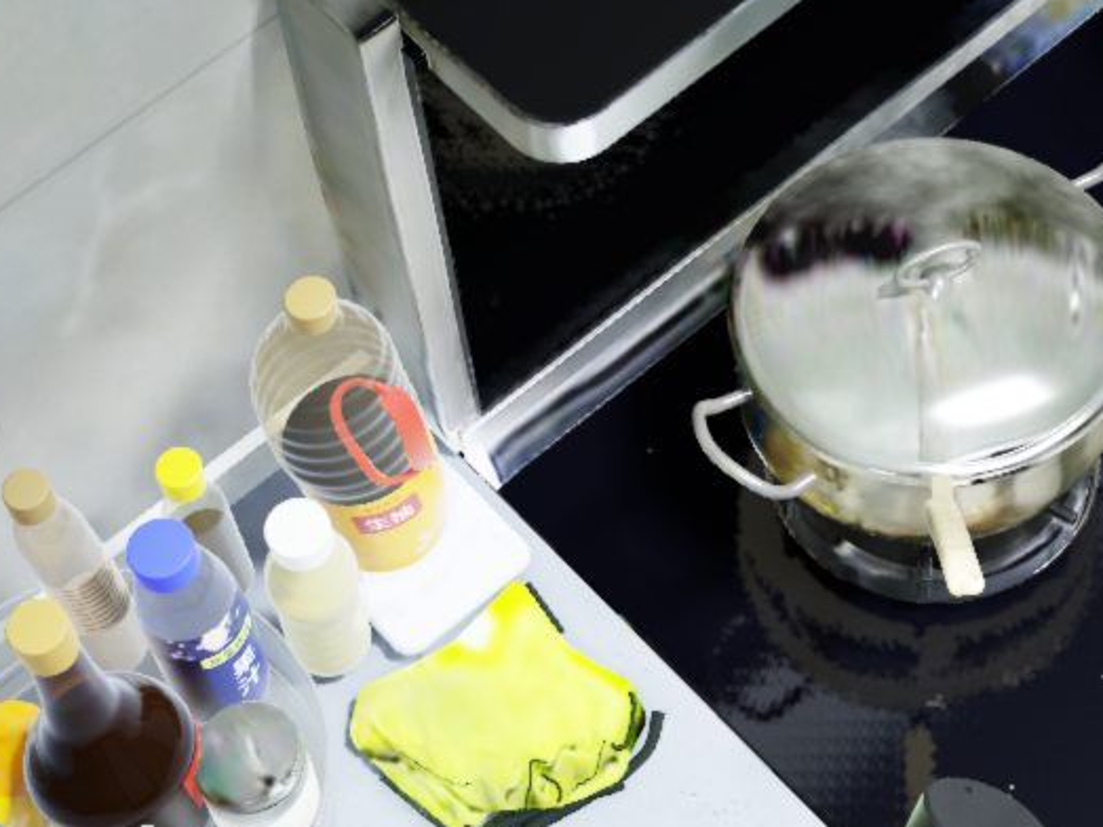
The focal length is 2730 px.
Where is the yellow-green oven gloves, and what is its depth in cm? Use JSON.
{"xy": [528, 749], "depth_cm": 169.7}
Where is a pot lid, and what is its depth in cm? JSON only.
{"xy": [939, 342], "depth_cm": 163.5}
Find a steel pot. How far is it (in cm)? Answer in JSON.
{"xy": [865, 494], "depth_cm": 166.0}
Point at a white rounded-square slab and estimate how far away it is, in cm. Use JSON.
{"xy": [435, 600], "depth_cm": 176.0}
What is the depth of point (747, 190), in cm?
187.3
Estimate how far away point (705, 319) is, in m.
1.880
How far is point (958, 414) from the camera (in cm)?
161.9
